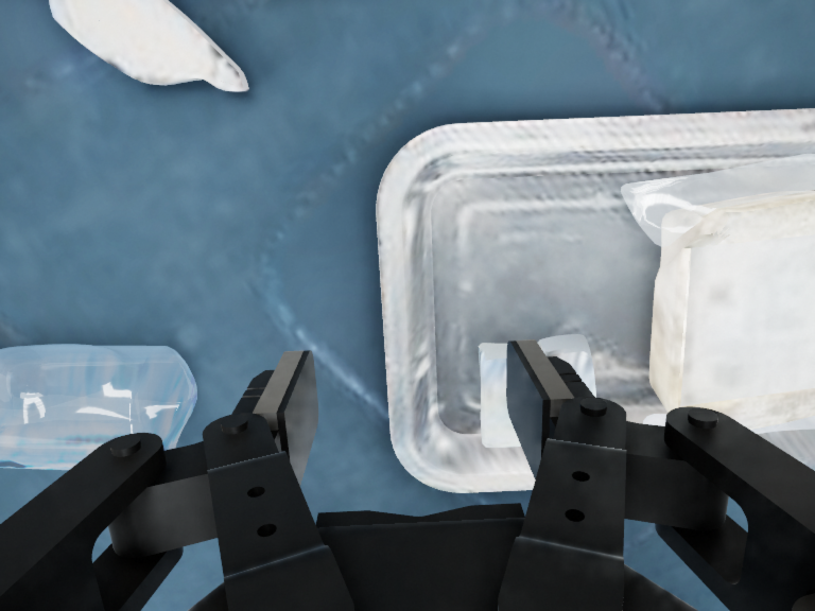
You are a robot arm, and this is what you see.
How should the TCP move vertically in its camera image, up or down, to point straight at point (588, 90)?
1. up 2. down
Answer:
1. up
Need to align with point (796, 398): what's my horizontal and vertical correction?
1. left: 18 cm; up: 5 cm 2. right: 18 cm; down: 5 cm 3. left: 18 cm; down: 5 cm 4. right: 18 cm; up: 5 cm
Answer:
2. right: 18 cm; down: 5 cm
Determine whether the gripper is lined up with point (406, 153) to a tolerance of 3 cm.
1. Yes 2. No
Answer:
2. No
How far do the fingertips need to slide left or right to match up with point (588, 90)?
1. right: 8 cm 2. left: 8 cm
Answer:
1. right: 8 cm
